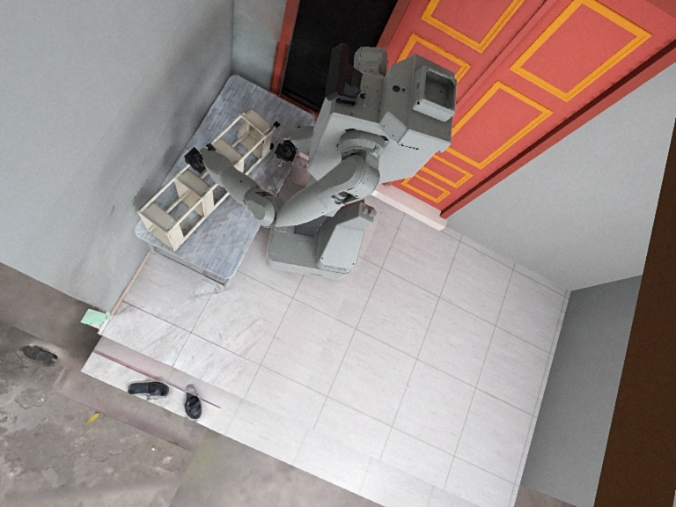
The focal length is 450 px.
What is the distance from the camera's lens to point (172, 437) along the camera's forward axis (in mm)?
2765

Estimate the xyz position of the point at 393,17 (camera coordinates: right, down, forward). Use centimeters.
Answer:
(22.2, -93.7, 180.3)

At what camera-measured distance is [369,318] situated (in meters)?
2.89

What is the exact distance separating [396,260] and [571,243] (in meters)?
1.06

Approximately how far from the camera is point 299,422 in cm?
263.9

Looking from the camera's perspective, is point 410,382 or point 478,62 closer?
point 478,62

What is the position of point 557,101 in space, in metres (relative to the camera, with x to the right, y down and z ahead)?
(0.920, -0.636, 1.904)

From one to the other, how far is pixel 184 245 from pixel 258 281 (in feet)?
2.06

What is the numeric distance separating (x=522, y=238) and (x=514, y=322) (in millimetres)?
606

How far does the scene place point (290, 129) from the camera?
100.33 inches

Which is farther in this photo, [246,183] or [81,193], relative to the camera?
[246,183]

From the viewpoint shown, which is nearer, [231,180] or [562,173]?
[231,180]

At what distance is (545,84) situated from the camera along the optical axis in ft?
6.07

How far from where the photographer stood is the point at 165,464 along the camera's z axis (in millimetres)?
2722

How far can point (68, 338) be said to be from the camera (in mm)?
2761

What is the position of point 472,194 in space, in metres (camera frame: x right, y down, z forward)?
(0.795, -0.352, 2.692)

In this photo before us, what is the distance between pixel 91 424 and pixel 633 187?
3.17m

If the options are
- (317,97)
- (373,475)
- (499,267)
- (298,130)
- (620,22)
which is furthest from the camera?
(499,267)

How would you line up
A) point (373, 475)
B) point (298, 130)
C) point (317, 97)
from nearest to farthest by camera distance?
point (298, 130) < point (317, 97) < point (373, 475)

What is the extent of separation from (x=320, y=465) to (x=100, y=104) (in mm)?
2273

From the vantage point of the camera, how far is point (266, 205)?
1691 mm

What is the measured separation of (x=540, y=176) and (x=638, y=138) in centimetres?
49.9

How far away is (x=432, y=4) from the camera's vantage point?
173.0cm
